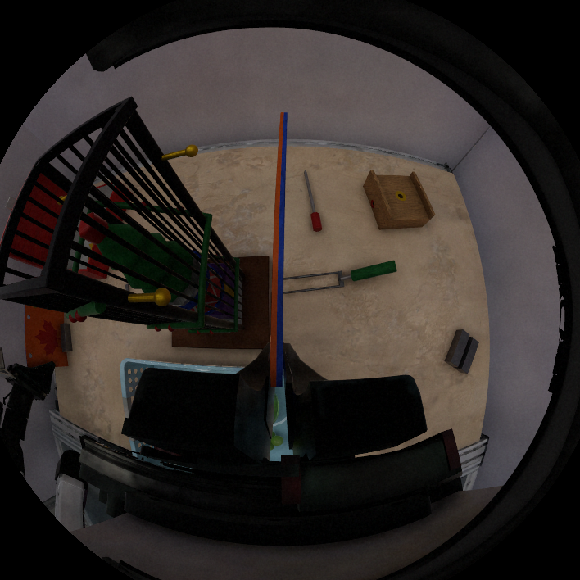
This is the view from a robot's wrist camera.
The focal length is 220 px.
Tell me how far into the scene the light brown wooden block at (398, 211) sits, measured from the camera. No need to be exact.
36 centimetres
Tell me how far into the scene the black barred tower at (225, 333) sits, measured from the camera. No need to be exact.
34 centimetres
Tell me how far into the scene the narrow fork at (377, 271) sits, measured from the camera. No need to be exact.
33 centimetres
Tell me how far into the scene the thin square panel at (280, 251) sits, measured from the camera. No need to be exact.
8 centimetres
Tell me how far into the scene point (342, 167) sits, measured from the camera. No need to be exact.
43 centimetres
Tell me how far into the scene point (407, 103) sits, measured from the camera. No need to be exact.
31 centimetres
